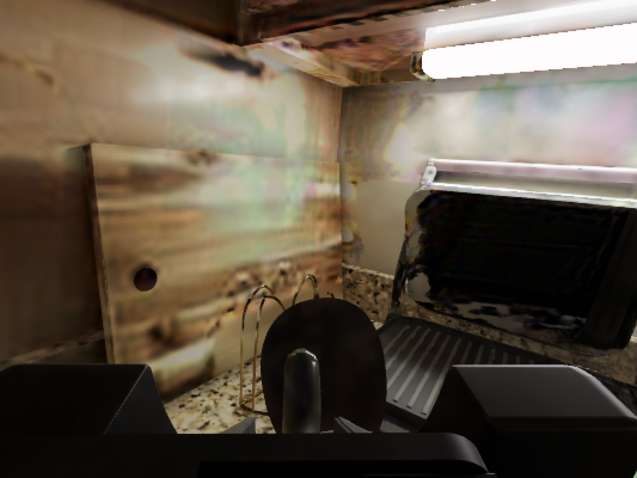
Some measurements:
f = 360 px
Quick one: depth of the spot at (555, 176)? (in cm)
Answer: Roughly 53.1 centimeters from the viewpoint.
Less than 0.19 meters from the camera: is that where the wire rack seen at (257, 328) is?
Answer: no
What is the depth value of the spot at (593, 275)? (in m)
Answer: About 0.431 meters.
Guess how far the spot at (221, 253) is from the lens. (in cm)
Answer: The camera is 50.8 centimeters from the spot at (221, 253).
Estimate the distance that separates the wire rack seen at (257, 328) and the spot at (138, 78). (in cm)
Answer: Somewhere around 32.4 centimeters.
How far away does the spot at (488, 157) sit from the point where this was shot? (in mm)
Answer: 608 millimeters or so.
